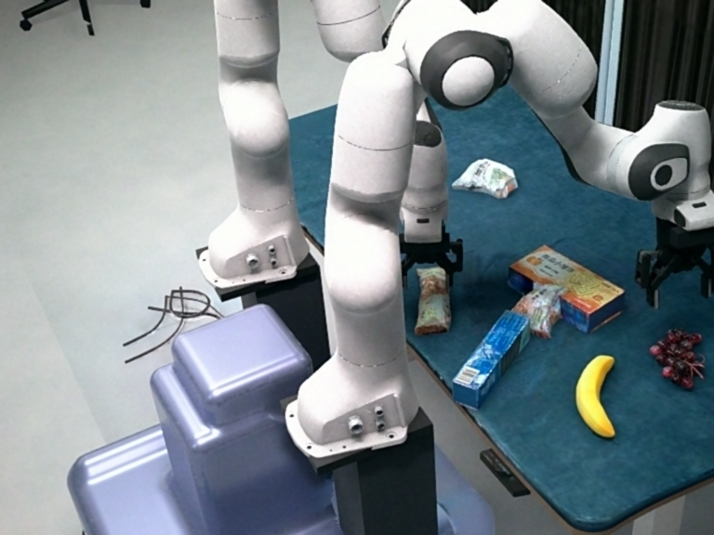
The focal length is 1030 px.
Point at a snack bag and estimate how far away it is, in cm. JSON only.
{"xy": [542, 301], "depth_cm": 186.1}
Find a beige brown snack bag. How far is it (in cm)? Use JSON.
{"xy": [439, 320], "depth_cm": 188.0}
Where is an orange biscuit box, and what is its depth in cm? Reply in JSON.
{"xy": [586, 309], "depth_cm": 182.5}
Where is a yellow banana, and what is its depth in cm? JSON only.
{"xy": [599, 363], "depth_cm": 173.5}
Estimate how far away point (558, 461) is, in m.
1.613
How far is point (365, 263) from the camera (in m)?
1.412
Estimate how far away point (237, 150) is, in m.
1.866
